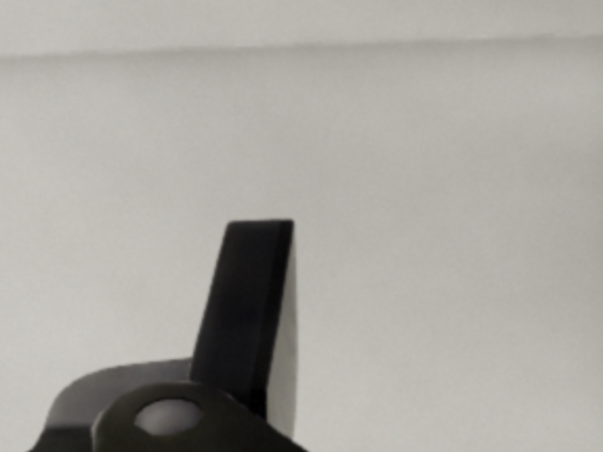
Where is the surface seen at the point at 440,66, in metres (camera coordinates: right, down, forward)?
(0.024, -0.028, 0.253)

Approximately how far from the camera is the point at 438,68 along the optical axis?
25.3 cm

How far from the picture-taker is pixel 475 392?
28.0cm

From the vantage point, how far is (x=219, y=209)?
0.268 meters

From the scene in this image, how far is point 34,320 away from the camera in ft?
0.923

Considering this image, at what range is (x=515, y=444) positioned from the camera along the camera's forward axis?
11.18 inches

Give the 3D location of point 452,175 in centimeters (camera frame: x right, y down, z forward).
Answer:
(2.7, -0.9, 26.1)

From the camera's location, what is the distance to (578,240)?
10.40 inches

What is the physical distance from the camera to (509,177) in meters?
0.260

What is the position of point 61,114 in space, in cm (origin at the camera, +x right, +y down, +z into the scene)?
(-4.2, -2.0, 26.3)

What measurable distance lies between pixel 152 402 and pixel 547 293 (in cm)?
16.4

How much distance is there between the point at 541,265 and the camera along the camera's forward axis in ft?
0.876

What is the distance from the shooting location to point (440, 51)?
25.2 centimetres
